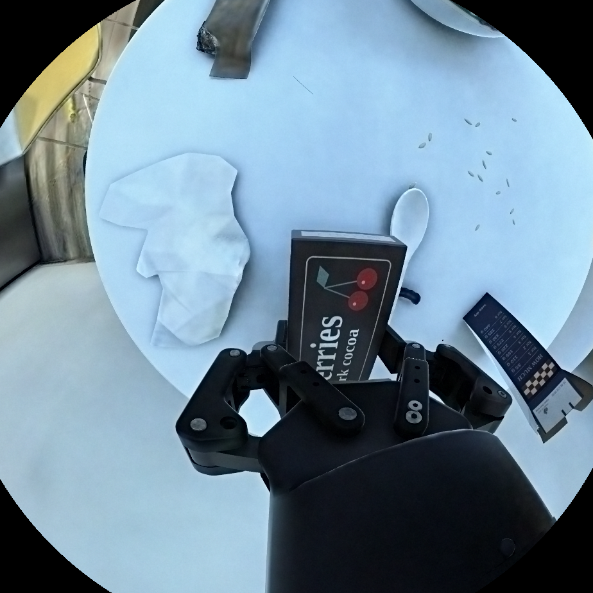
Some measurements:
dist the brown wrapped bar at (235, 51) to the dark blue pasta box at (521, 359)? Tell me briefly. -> About 32.5 centimetres, straight-line.
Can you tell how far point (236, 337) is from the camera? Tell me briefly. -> I'd say 21.9 centimetres.
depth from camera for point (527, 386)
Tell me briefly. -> 11.9 centimetres or so.
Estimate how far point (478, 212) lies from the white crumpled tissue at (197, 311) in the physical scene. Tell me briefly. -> ~26.2 centimetres
